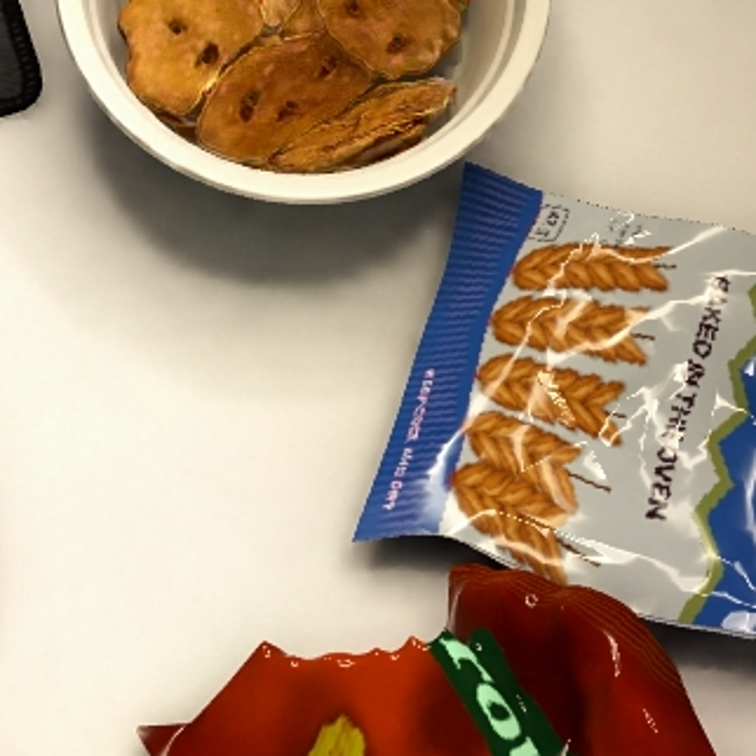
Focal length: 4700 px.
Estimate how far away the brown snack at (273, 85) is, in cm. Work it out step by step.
True size ≈ 3.3 cm
Edges: (251, 47), (303, 135)
Size in the image = √((303 − 251)² + (135 − 47)²) = 102 px
Depth = focal length × true size ÷ size in the image = 4700 × 3.3 ÷ 102 = 152.1 cm
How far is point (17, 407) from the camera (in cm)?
148.5
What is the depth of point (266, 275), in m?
1.50
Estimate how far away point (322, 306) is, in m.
1.50
